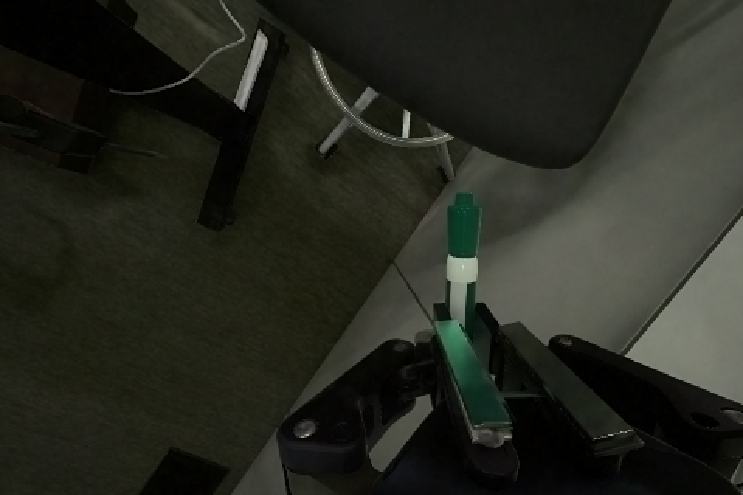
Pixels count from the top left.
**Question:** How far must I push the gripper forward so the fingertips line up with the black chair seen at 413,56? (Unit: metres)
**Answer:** approximately 0.212 m

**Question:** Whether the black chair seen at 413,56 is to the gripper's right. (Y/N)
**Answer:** N

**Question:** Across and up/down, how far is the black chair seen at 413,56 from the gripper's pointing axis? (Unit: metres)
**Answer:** 0.015 m left, 0.191 m up

